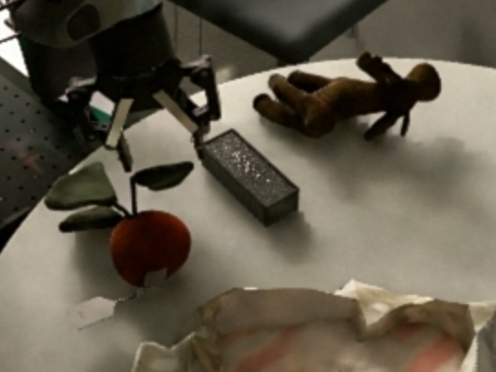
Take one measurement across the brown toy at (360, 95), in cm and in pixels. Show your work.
Actual span: about 19.6 cm
Endpoints: (272, 92), (437, 98)
Span in the image = sqrt((437 - 272)^2 + (98 - 92)^2) = 165 px
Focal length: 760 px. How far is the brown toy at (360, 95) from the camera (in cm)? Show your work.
Depth = focal length * actual span / span in the image = 760 * 19.6 / 165 = 90.3 cm
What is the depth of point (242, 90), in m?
0.976
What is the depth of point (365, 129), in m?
0.933
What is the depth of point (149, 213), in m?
0.747
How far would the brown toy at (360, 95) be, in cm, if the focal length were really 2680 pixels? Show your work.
Depth = focal length * actual span / span in the image = 2680 * 19.6 / 165 = 318.4 cm
